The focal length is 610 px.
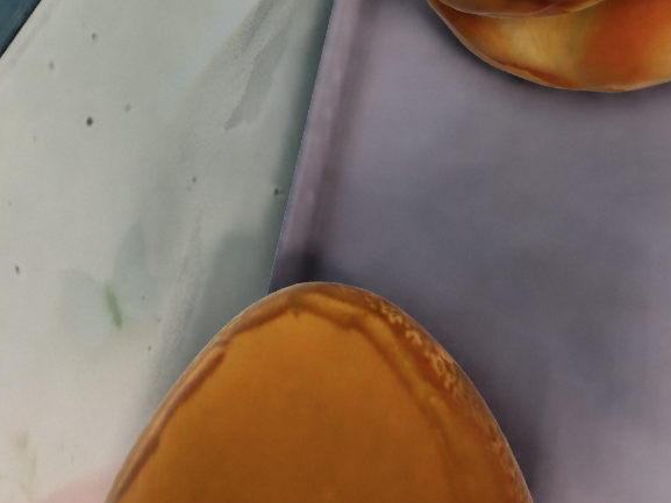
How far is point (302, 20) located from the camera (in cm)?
17.5

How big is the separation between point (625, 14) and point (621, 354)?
67 millimetres

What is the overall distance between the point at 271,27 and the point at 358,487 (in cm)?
13.6

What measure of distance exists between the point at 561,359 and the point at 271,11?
125 mm

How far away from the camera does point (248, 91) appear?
18.1 centimetres

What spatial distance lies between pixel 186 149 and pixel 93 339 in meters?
0.070

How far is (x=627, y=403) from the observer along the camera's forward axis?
12.8cm

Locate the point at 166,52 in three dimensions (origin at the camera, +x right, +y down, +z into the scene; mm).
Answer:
(-55, -64, 196)

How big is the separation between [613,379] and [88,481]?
159 millimetres

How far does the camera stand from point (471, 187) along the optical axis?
0.479 feet

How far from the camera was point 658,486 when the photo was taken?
0.124 metres

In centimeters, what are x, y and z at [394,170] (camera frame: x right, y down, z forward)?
(1.5, -2.0, 15.5)

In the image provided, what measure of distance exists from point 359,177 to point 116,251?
3.50 inches

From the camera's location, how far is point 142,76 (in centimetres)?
19.9

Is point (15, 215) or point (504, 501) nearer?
point (504, 501)

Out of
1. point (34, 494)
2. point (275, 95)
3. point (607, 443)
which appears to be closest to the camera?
point (607, 443)

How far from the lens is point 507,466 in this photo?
0.340ft

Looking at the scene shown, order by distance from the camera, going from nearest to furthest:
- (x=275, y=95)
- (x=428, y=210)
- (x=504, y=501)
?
1. (x=504, y=501)
2. (x=428, y=210)
3. (x=275, y=95)

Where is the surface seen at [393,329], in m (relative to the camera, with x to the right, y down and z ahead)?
(0.010, 0.014, 0.109)

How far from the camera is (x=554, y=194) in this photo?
5.44 inches

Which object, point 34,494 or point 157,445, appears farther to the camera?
point 34,494

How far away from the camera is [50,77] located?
0.717 feet

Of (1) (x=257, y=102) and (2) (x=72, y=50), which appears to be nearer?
(1) (x=257, y=102)
